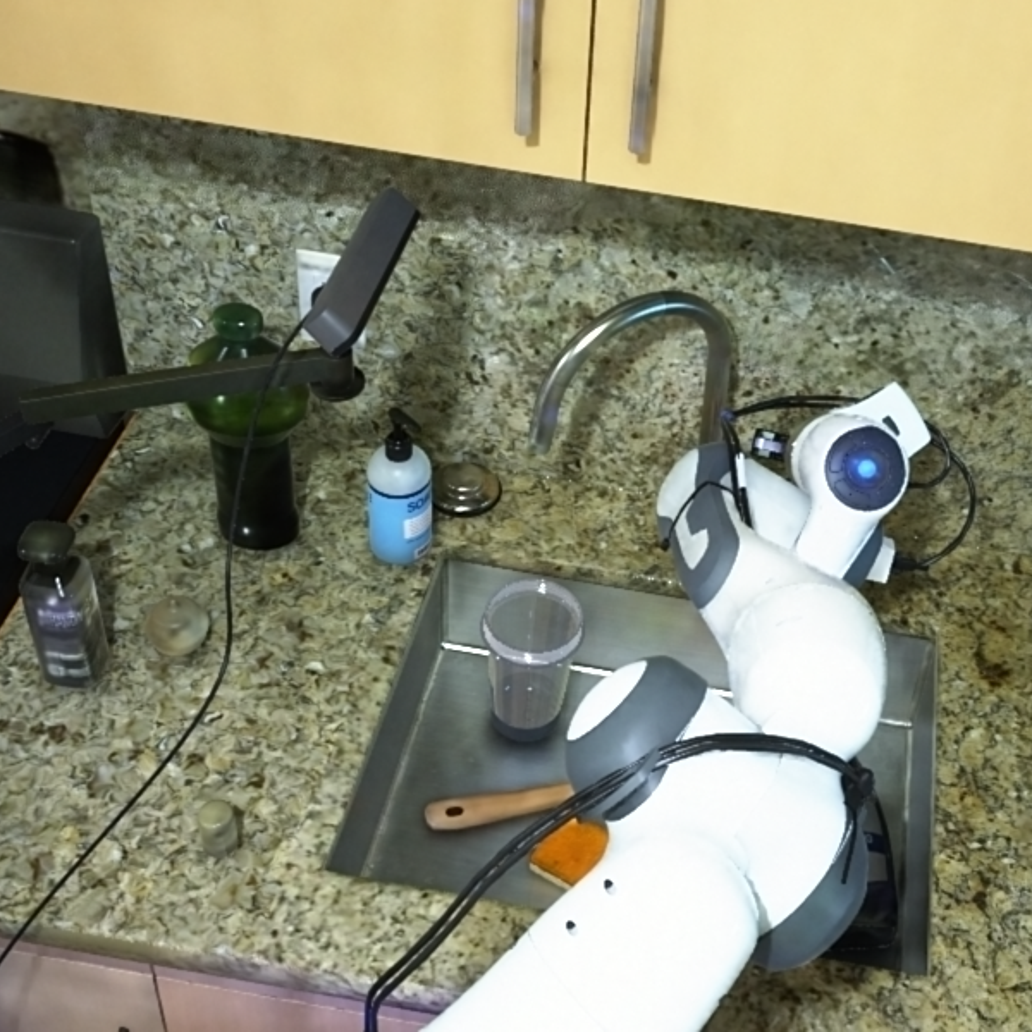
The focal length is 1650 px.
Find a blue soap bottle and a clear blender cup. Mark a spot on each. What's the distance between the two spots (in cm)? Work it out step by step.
Blue soap bottle: at (399, 534), depth: about 164.5 cm
Clear blender cup: at (537, 661), depth: about 161.5 cm
Difference in the image plane: about 18.6 cm
Depth difference = 164.5 - 161.5 = 3.0 cm
Straight-line distance = sqrt(difference in the image plane^2 + depth difference^2) = sqrt(18.6^2 + 3.0^2) = 18.8 cm
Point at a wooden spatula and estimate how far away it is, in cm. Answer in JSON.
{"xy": [501, 809], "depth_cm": 164.1}
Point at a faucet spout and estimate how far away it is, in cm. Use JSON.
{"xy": [568, 362], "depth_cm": 146.2}
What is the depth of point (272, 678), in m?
1.552
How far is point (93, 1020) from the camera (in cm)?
149.5
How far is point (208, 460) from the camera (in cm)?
176.7
